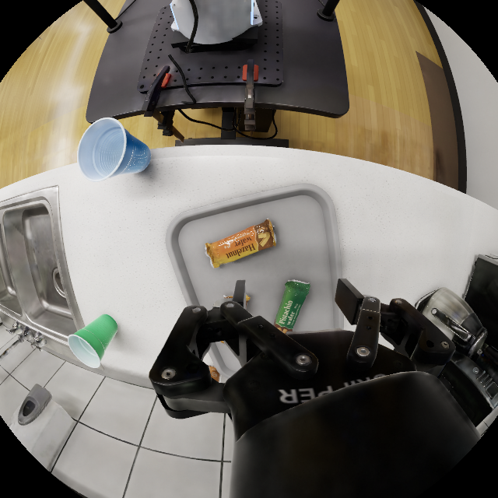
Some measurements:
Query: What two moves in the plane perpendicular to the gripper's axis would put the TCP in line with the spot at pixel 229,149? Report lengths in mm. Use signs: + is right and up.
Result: (-73, 154)
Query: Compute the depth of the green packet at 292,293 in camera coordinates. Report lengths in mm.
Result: 363
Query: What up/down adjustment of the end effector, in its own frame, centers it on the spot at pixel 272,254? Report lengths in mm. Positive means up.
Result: -33
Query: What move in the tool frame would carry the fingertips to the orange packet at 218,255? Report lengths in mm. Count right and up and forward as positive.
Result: (-90, -25, 168)
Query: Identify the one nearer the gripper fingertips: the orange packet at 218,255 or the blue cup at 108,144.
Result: orange packet
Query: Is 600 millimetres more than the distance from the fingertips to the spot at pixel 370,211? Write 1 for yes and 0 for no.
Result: 1
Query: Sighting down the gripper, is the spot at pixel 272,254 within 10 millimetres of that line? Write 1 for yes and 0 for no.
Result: 0
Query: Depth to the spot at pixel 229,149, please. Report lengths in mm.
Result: 321
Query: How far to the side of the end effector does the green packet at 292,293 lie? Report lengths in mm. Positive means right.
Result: 39
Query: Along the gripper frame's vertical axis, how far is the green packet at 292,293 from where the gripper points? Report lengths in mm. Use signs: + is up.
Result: -100
